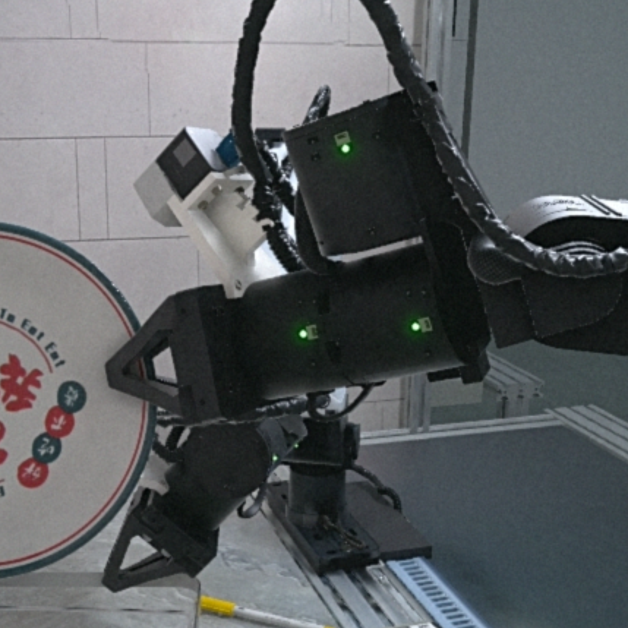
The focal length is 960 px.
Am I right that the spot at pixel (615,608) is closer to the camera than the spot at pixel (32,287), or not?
No.

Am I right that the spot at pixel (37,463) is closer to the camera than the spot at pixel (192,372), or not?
No.

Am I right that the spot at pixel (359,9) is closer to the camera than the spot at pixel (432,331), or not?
No.

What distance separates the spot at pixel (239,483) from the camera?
Approx. 64.6 cm.

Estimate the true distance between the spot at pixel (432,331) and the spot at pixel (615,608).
Approx. 65.1 cm.

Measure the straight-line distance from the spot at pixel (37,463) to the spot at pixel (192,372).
Approx. 14.3 cm.

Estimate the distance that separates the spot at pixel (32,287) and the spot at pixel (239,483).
Approx. 19.9 cm.

